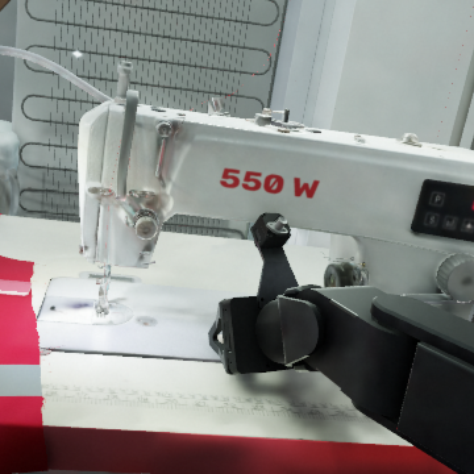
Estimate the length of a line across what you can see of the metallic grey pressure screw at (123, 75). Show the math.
Real size ≈ 3.6 cm
Edge pixels: (119, 98), (126, 62)
Apparent size = sqrt((126 - 119)^2 + (98 - 62)^2) = 37 px
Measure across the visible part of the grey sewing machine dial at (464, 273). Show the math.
Real size ≈ 4.7 cm
Edge pixels: (452, 298), (473, 255)
Apparent size = sqrt((473 - 452)^2 + (298 - 255)^2) = 48 px
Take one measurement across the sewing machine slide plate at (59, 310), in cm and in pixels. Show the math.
Real size ≈ 5.4 cm
Edge pixels: (41, 308), (91, 312)
Apparent size = sqrt((91 - 41)^2 + (312 - 308)^2) = 50 px
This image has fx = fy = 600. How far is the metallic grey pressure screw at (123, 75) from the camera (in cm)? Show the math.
Depth = focal length * real size / apparent size = 600 * 3.6 / 37 = 58.4 cm
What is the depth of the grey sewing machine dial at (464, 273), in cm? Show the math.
Depth = focal length * real size / apparent size = 600 * 4.7 / 48 = 58.8 cm
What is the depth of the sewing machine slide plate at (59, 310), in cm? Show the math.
Depth = focal length * real size / apparent size = 600 * 5.4 / 50 = 64.8 cm
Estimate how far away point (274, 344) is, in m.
0.495
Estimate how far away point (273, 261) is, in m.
0.536
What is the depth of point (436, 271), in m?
0.609
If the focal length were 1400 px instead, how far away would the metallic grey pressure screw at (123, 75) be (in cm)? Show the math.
Depth = focal length * real size / apparent size = 1400 * 3.6 / 37 = 136.2 cm
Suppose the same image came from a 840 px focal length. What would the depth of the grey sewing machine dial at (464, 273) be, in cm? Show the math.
Depth = focal length * real size / apparent size = 840 * 4.7 / 48 = 82.2 cm
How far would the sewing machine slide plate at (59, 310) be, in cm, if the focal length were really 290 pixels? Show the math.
Depth = focal length * real size / apparent size = 290 * 5.4 / 50 = 31.3 cm
